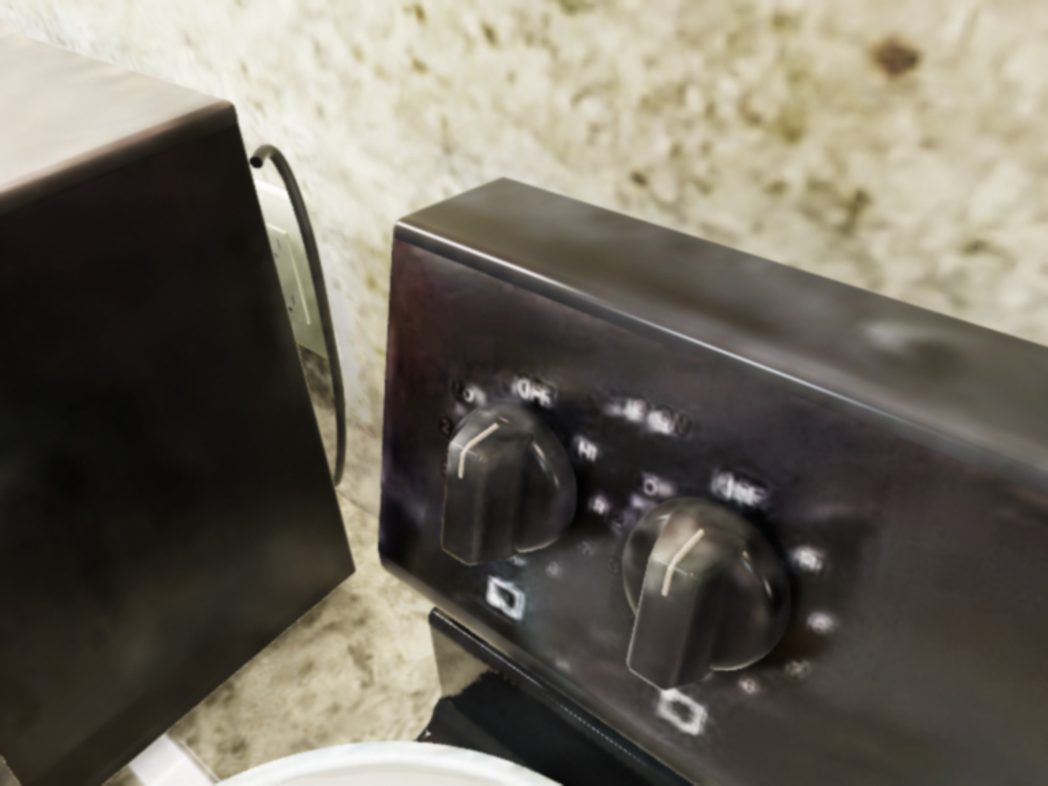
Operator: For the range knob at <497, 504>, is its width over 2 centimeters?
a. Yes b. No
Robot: a. Yes
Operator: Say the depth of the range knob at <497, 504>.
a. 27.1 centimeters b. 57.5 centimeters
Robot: a. 27.1 centimeters
